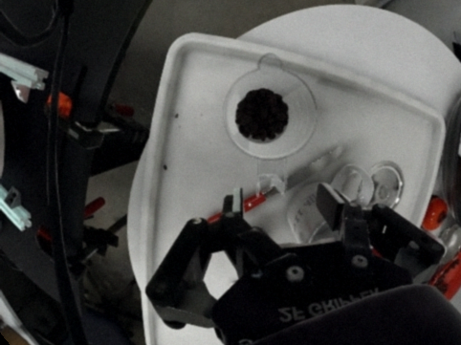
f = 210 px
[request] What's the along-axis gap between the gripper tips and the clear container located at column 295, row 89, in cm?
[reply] ~5.4 centimetres
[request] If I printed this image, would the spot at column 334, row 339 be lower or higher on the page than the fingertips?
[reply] Lower
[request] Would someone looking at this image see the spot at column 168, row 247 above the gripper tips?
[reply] No
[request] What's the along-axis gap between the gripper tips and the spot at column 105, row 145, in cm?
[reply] ~20.2 centimetres
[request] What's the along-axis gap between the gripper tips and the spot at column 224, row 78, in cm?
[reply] ~11.8 centimetres
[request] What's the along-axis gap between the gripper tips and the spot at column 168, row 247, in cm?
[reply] ~8.6 centimetres
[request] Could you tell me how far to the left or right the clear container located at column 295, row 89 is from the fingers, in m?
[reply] 0.022 metres right
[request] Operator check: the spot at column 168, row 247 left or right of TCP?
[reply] Left
